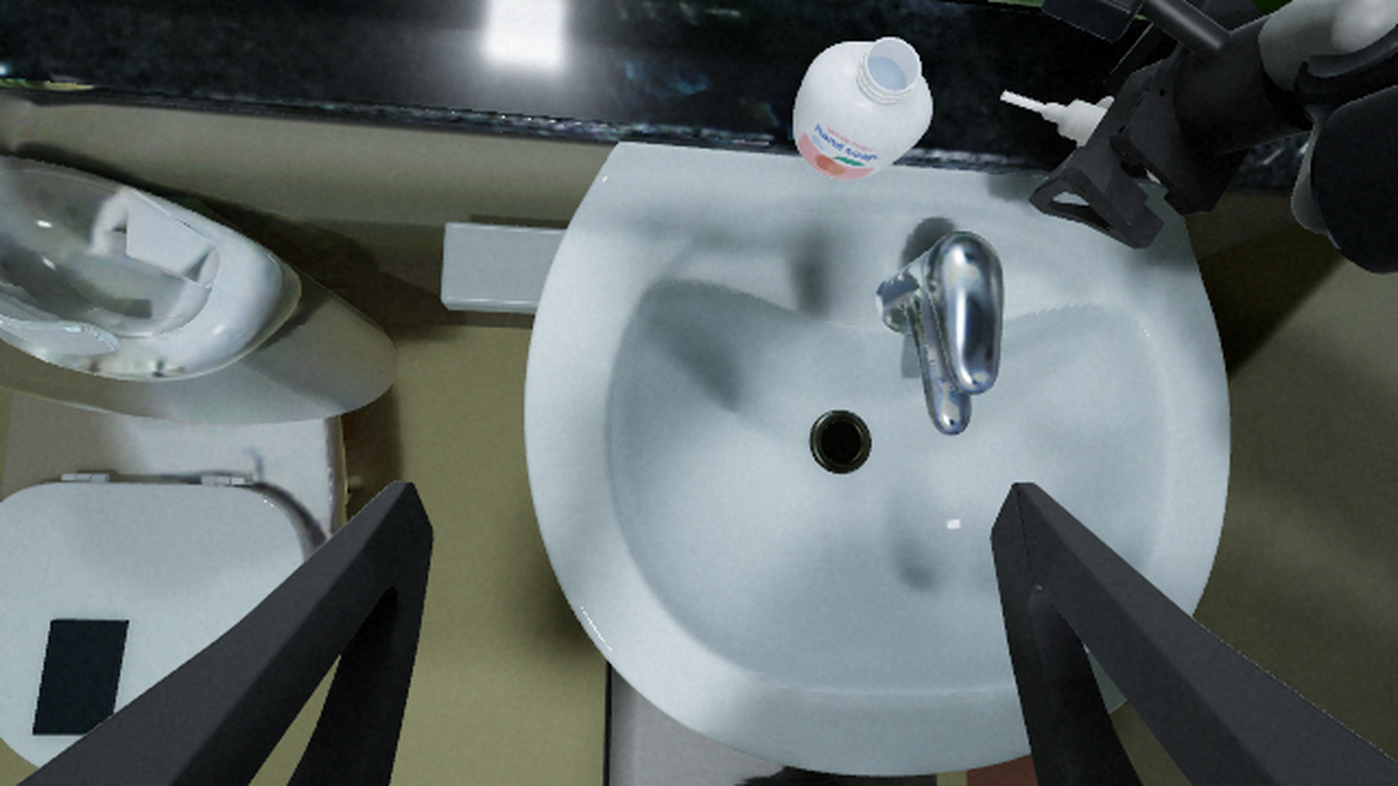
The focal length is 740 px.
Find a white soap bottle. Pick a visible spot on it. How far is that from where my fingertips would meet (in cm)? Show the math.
Where the fingertips would meet: pixel (712, 504), depth ~ 11.6 cm
White soap bottle: pixel (863, 97), depth ~ 44.8 cm
Forward = object depth - fingertip depth = 44.8 - 11.6 = 33.2 cm
Right of the fingertips ~ 9.7 cm
Down from the fingertips ~ -19.6 cm
Distance = sqrt(forward**2 + right**2 + down**2) = sqrt(33.2**2 + 9.7**2 + (-19.6)**2) = 39.8 cm
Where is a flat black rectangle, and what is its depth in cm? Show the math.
Position in the image: (73, 675)
Edge pixels: (71, 735), (90, 620)
Size in pixels = sqrt((90 - 71)**2 + (735 - 620)**2) = 117 px
Actual size ~ 11.3 cm
Distance from the camera = focal length * actual size / size in pixels = 740 * 11.3 / 117 = 71.5 cm
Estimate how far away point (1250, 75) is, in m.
0.34
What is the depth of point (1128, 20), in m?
0.35
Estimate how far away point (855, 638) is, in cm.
63.9
